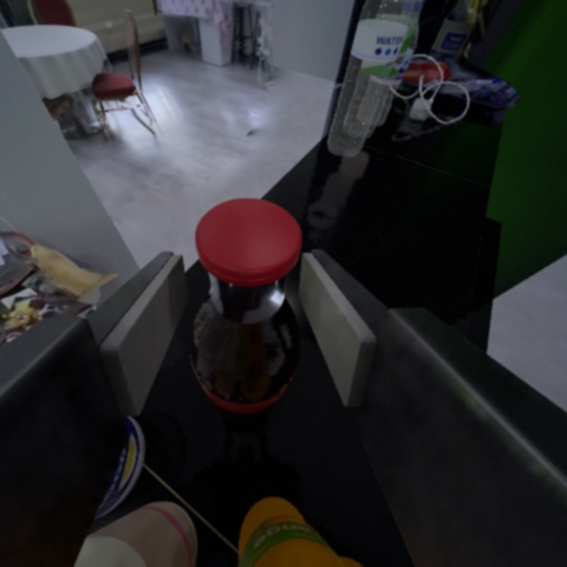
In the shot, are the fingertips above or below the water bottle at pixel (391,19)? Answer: below
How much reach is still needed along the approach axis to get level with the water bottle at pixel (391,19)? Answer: 33.5 cm
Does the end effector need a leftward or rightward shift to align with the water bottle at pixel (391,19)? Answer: right
